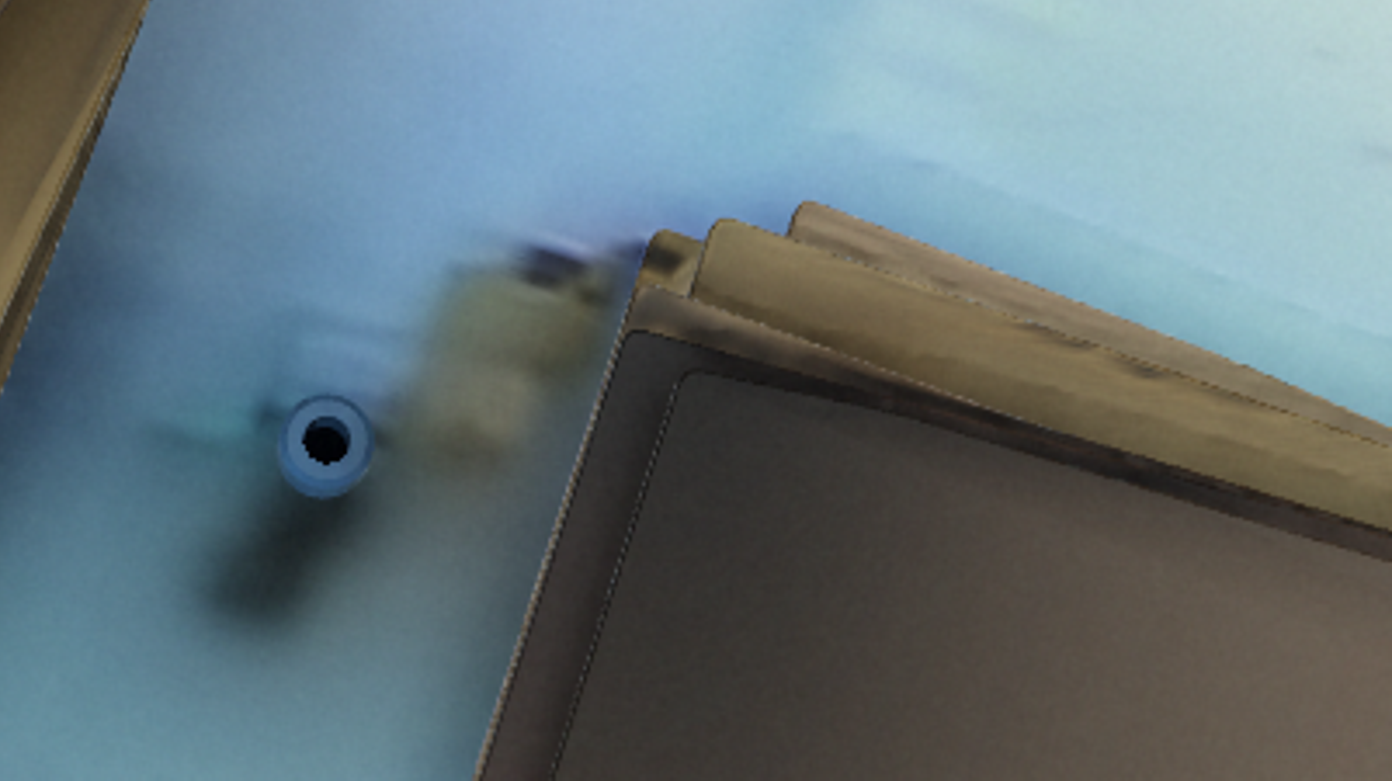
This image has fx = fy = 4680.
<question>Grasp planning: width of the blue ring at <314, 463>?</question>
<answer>approximately 12 mm</answer>
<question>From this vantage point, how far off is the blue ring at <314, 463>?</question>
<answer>approximately 585 mm</answer>
